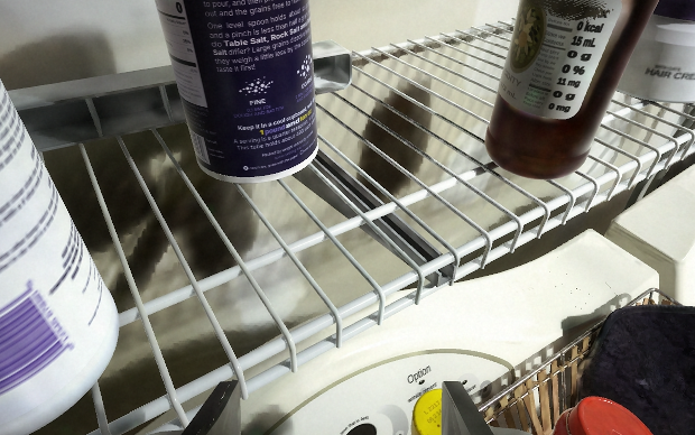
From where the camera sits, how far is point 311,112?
0.921 ft

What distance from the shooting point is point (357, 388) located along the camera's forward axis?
0.363 meters

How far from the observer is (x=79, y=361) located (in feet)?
0.540

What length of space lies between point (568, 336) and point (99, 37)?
1.772 feet

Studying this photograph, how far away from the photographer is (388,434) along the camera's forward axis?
1.246ft

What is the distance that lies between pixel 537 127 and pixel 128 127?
290mm

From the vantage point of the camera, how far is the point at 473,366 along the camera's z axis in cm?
41.8

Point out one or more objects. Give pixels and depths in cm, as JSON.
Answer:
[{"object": "bottle", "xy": [577, 35], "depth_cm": 22.9}, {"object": "brown basket", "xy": [520, 397], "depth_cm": 40.8}]

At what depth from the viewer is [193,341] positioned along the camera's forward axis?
632mm

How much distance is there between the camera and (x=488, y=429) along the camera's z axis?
110mm

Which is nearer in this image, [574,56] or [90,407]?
[574,56]

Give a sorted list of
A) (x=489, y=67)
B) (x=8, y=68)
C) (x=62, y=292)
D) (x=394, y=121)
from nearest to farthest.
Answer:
(x=62, y=292) → (x=8, y=68) → (x=394, y=121) → (x=489, y=67)

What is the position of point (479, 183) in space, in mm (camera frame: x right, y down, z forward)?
(248, -65, 831)

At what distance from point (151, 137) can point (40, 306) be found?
0.329m

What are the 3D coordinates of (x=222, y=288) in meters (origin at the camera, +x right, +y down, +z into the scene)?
(-0.172, 0.098, 0.607)

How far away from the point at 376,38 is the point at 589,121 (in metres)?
0.323

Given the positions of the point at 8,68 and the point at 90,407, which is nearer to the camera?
the point at 8,68

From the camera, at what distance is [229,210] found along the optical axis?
54.1 centimetres
